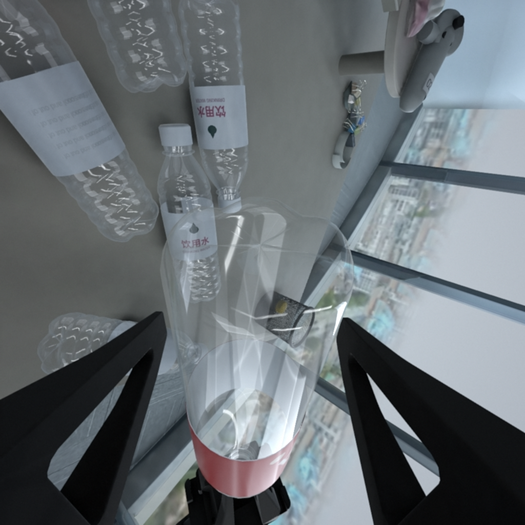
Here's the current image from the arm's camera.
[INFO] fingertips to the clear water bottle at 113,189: 115 millimetres to the left, then 23 millimetres up, then 127 millimetres forward
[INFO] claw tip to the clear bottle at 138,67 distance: 219 millimetres
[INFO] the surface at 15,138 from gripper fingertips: 234 millimetres
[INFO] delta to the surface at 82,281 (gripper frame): 180 millimetres to the left, then 74 millimetres down, then 136 millimetres forward
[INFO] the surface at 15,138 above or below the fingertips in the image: above
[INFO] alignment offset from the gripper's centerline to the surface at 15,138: 181 millimetres to the left, then 59 millimetres up
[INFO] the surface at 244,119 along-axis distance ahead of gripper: 246 millimetres
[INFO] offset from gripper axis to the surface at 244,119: 14 millimetres to the left, then 67 millimetres up
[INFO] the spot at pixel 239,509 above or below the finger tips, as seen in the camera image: below
